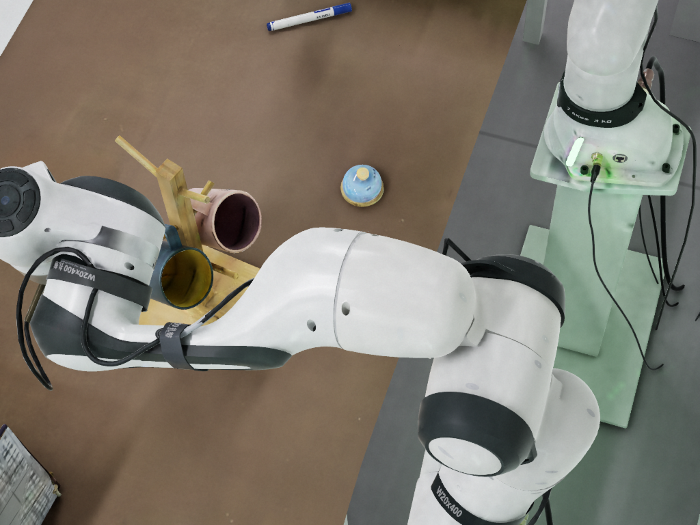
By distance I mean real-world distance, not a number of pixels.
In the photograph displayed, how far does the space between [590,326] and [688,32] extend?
92.1 centimetres

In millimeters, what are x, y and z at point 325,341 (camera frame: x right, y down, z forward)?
(-22, 72, 1199)

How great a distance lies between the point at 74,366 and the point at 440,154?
0.92m

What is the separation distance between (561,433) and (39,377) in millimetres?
516

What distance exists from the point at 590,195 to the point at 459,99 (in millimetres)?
258

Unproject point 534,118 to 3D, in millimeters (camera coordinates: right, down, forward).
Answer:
(420, -328, 2990)

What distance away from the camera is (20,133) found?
208.5cm

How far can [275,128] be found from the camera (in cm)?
207.5

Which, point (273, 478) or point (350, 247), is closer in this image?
point (350, 247)

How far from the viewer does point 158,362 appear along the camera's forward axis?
4.046ft

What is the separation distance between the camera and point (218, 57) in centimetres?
215.1

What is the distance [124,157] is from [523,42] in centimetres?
134.3

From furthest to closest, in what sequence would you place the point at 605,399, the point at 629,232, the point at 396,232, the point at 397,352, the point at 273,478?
1. the point at 605,399
2. the point at 629,232
3. the point at 396,232
4. the point at 273,478
5. the point at 397,352

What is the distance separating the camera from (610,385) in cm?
262.7

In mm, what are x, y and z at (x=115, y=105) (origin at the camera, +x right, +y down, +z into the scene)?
(-377, -252, 2107)

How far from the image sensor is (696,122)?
2.97 meters

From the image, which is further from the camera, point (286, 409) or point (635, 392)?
point (635, 392)

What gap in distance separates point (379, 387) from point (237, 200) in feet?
1.08

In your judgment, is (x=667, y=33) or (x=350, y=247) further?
(x=667, y=33)

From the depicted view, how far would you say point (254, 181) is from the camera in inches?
79.74

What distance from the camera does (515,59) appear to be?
3.08 m

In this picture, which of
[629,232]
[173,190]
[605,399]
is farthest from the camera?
[605,399]

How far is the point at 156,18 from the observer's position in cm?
219.7
